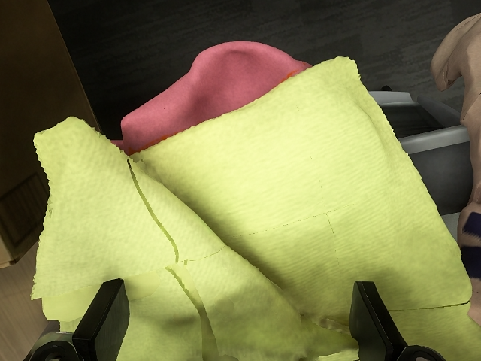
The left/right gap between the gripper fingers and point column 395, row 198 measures six centimetres to the right.
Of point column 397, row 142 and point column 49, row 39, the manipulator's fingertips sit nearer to point column 397, row 142.
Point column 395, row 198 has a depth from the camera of seventeen centimetres.
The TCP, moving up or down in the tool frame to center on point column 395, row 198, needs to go three centimetres up.
